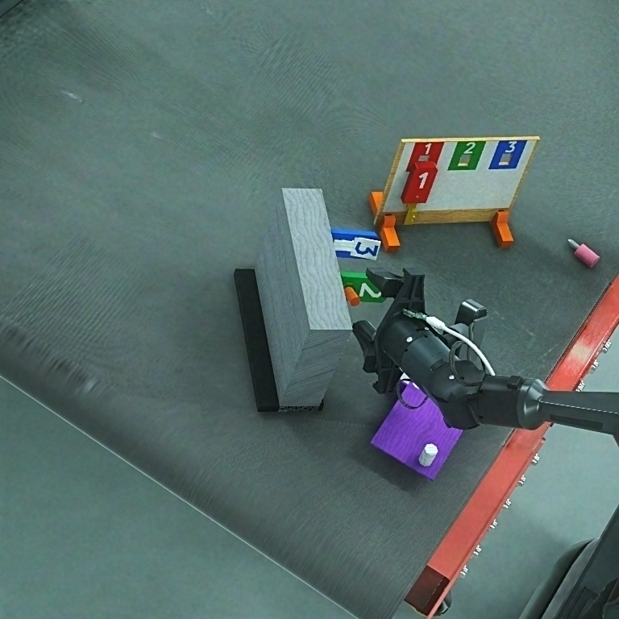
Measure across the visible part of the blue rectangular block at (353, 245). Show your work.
Real size ≈ 3.7 cm
Edge pixels: (353, 258), (355, 230)
Size in the image = √((355 - 353)² + (258 - 230)²) = 28 px
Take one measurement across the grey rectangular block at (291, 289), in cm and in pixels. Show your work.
Real size ≈ 26.3 cm
Edge pixels: (276, 204), (312, 410)
Size in the image = √((312 - 276)² + (410 - 204)²) = 209 px
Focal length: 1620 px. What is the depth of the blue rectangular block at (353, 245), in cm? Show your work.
Depth = focal length × real size / size in the image = 1620 × 3.7 / 28 = 214.1 cm
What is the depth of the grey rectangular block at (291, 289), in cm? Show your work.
Depth = focal length × real size / size in the image = 1620 × 26.3 / 209 = 203.9 cm
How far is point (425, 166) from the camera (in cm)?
216.5
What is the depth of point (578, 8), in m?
2.643
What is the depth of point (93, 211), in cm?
215.4
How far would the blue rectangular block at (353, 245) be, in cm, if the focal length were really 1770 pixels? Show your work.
Depth = focal length × real size / size in the image = 1770 × 3.7 / 28 = 233.9 cm
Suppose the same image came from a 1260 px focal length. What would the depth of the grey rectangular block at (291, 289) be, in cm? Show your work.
Depth = focal length × real size / size in the image = 1260 × 26.3 / 209 = 158.6 cm
